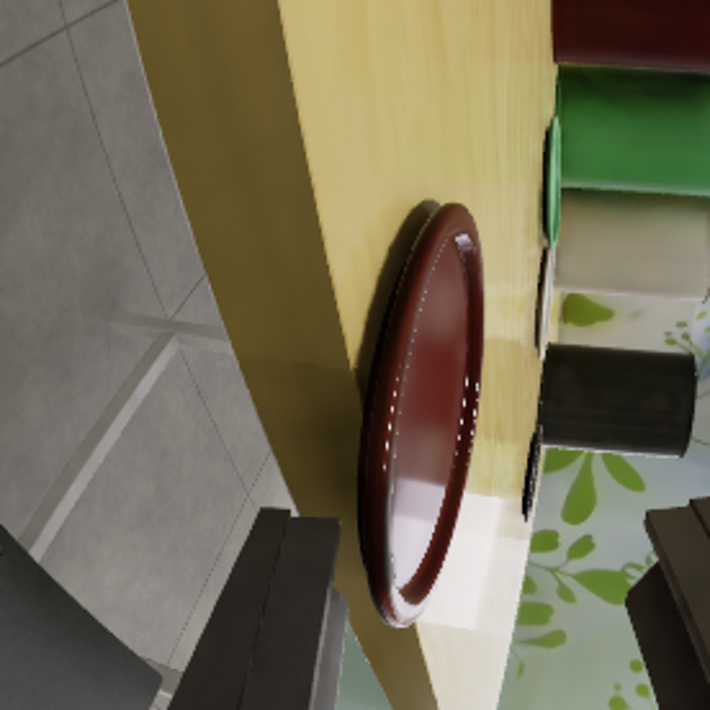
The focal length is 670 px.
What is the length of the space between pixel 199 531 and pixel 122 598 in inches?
11.62

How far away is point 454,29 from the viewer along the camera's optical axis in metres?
0.131

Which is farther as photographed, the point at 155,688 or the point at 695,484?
the point at 695,484

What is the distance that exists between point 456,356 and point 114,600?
125.1cm

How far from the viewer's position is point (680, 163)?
0.433 m

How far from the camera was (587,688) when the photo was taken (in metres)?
0.616

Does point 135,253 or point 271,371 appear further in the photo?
point 135,253

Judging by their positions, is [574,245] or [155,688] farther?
[155,688]

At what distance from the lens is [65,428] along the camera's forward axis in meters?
1.040

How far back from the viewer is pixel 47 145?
90.1 centimetres

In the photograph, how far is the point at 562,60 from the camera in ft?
1.345

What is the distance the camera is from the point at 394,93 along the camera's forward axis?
9.9 cm

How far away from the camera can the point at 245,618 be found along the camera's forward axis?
80mm

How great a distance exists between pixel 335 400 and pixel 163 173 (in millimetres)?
1194

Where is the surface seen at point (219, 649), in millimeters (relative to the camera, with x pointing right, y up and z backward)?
(-17, -36, -75)

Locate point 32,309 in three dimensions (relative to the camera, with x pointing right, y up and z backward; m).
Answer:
(-0.491, 0.053, -0.936)

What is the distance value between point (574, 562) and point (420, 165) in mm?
716
